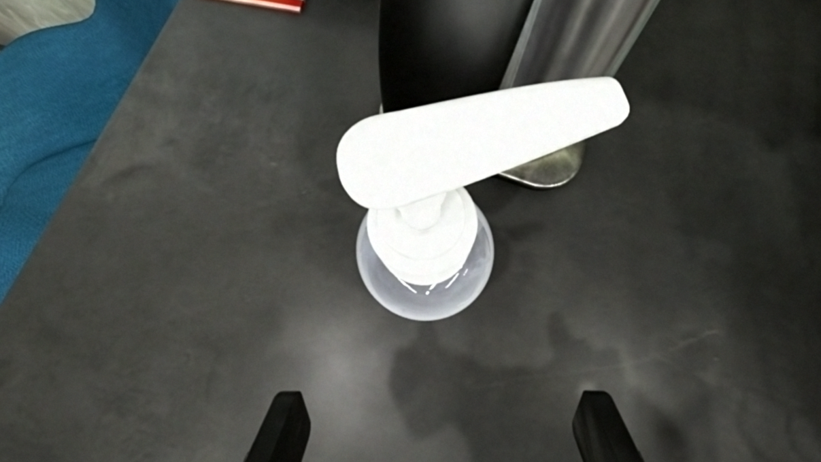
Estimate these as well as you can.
lateral move to align with the point at (127, 322): left by 225 millimeters
side offset from the fingertips to the point at (65, 337): left by 266 millimeters
the point at (127, 322) forward distance from tips along the approach axis: 101 millimeters
the point at (65, 337) approach depth from fingertips: 93 millimeters
